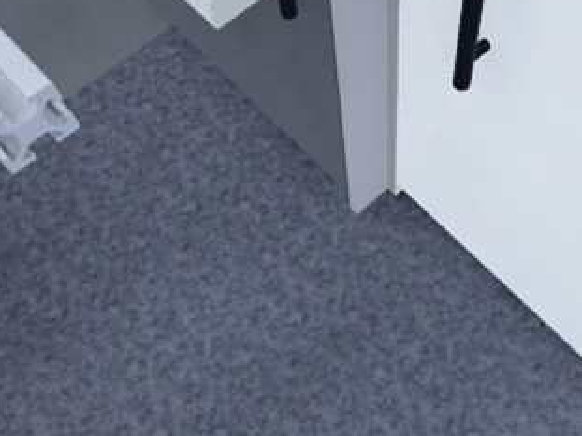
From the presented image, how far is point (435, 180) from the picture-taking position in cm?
73.5

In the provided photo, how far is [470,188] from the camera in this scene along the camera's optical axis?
683 millimetres

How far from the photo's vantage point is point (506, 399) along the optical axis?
75.2cm

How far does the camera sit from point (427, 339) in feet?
2.570

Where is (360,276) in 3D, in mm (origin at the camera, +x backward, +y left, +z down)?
(-817, -67, 56)

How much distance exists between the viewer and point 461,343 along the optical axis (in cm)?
77.8

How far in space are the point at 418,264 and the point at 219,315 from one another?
0.196 metres

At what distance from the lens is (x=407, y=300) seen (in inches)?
31.56

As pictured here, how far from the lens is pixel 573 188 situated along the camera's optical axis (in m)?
0.546

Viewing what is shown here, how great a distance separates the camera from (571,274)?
2.083ft

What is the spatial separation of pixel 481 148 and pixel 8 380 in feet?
1.591

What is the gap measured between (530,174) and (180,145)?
1.395 feet

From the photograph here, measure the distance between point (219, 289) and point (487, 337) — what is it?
26.0 cm

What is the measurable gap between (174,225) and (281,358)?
176 mm

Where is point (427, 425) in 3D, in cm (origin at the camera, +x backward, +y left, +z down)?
(-75.0, -12.3, 18.8)

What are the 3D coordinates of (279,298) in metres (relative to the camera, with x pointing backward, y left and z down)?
(-0.817, 0.010, 0.077)

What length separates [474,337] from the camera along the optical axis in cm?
77.9
